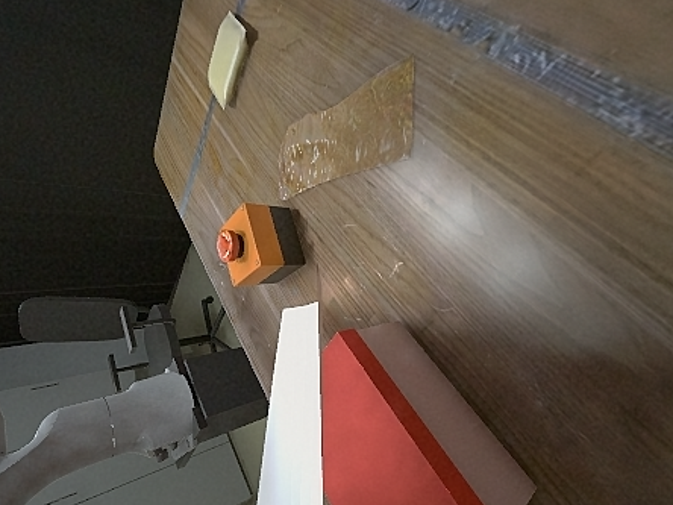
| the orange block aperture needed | 9.5 cm |
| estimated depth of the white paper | 29.0 cm |
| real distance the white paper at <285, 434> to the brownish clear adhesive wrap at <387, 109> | 30.0 cm |
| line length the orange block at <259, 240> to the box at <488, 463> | 28.7 cm |
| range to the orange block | 37.2 cm |
